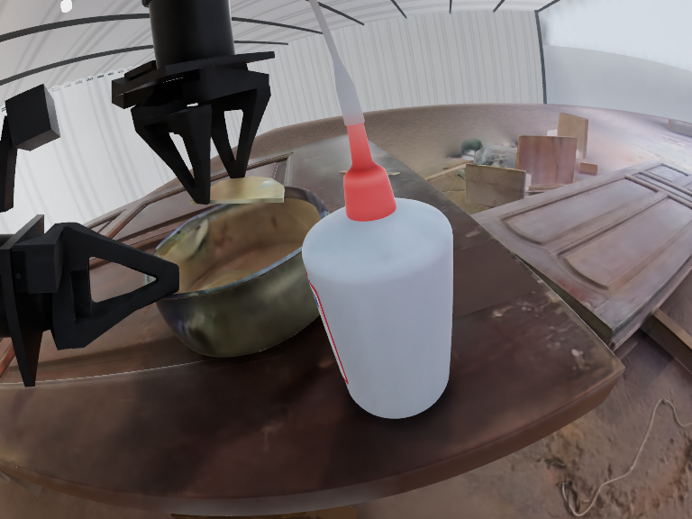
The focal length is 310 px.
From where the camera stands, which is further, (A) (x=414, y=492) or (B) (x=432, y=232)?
(A) (x=414, y=492)

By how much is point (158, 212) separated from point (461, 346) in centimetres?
66.5

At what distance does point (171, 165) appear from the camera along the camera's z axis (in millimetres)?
193

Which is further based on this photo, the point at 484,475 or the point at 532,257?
the point at 532,257

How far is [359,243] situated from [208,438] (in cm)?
13.6

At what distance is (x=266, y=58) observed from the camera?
0.19 metres

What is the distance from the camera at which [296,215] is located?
0.937 ft

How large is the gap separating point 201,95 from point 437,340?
0.18 metres

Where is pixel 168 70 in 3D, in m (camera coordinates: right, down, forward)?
(-0.095, -0.101, 0.127)

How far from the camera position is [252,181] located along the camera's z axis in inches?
8.97

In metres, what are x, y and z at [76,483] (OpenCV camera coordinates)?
(-0.170, 0.141, 0.106)

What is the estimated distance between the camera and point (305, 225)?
28.9 centimetres

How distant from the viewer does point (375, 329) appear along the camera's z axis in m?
0.10

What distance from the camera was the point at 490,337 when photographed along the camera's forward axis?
16.2 centimetres

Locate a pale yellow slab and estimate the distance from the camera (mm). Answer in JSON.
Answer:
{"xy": [273, 193], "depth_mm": 196}

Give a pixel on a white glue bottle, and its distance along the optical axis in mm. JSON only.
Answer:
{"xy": [396, 310], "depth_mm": 93}

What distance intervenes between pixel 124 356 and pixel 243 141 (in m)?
0.22

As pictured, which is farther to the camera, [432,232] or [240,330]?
[240,330]

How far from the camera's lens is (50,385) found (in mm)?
183
